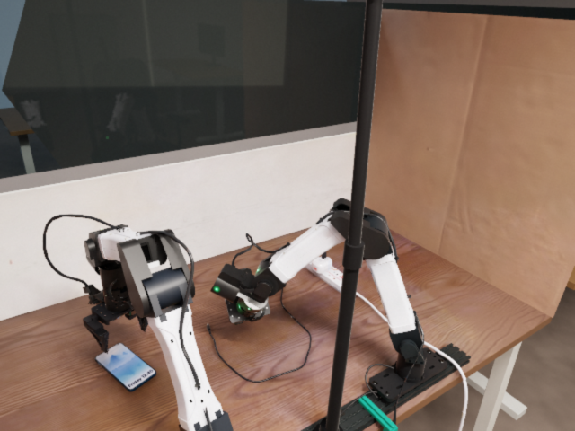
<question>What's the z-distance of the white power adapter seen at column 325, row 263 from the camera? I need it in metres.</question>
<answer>around 1.44 meters</answer>
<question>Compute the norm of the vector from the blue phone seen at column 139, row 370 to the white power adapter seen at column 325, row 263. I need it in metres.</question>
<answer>around 0.64 meters</answer>
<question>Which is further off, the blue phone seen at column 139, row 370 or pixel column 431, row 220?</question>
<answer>pixel column 431, row 220</answer>
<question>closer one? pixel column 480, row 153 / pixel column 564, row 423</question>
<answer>pixel column 480, row 153</answer>
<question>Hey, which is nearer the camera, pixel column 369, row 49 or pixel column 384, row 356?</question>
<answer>pixel column 369, row 49</answer>
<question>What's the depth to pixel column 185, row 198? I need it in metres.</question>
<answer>around 1.43 meters</answer>
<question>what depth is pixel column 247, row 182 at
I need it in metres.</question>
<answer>around 1.54 meters</answer>
